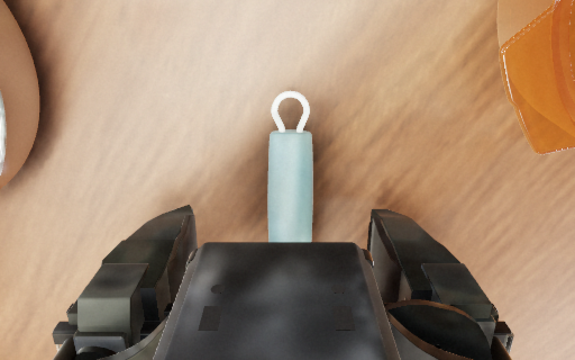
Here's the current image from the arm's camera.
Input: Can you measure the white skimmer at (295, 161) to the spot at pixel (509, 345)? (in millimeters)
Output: I get 70 mm.
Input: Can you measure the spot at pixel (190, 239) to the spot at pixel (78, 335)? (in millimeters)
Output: I get 41 mm.
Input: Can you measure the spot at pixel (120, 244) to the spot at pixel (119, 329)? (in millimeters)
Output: I get 26 mm.
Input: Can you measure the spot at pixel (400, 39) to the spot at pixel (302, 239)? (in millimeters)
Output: I get 65 mm.
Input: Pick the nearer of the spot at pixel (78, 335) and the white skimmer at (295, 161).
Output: Closer: the spot at pixel (78, 335)
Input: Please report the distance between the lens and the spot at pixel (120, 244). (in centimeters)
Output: The depth is 10.9 cm.
